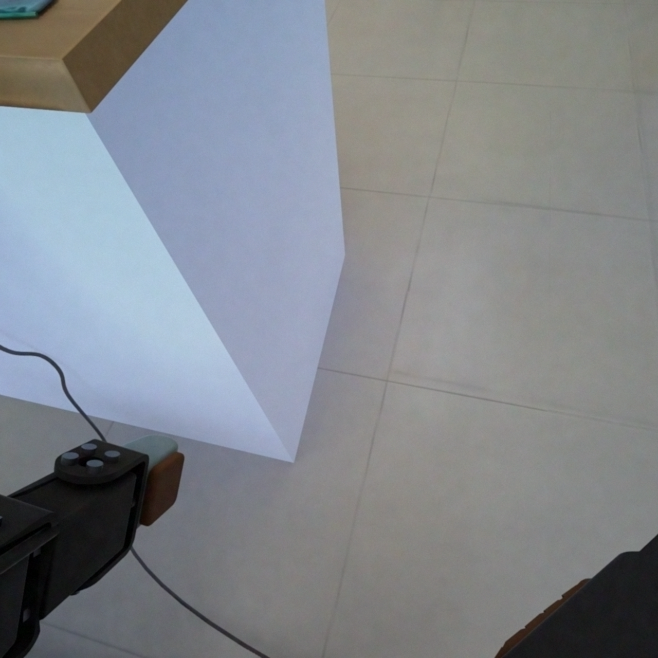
What's the camera-distance offset of pixel 576,177 beyond pixel 89,488? [metres] Round it. Reply in plain English.
by 1.21 m
What's the camera-distance offset of pixel 582,430 beyond pixel 141,500? [metres] Round it. Reply in plain English.
by 0.80 m
What's the camera-distance offset of pixel 573,559 beyond pixel 143,517? [metres] Round it. Reply in plain English.
by 0.68 m
